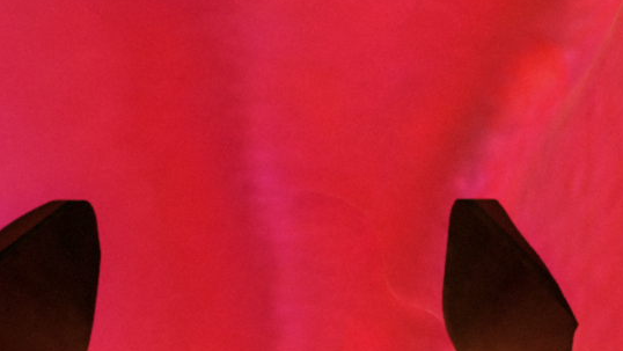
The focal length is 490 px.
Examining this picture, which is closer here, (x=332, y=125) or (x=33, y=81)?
(x=33, y=81)

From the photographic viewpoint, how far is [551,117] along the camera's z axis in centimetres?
6.1

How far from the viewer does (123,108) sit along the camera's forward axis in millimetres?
76

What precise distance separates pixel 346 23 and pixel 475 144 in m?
0.028

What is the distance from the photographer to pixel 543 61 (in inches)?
2.69

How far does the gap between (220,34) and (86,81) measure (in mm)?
22

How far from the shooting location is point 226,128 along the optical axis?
0.277 feet

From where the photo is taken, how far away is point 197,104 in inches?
3.20

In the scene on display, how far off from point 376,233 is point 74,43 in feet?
0.188

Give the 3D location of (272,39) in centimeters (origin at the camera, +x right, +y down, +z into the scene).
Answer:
(-0.6, -2.2, 8.0)

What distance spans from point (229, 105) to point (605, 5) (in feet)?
0.182

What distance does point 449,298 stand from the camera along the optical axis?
75 millimetres

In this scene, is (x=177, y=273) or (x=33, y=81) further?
(x=177, y=273)

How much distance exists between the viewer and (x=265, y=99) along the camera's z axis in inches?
3.31

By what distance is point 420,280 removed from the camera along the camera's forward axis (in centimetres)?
8.3

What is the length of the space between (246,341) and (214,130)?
0.040m

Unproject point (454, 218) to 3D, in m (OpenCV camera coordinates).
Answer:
(0.021, 0.006, 0.073)

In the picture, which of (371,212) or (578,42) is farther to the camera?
(371,212)

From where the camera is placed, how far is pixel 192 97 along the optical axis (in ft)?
0.265

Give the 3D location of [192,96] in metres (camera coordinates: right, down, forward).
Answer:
(-0.020, -0.013, 0.081)

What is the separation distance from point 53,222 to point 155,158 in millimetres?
23
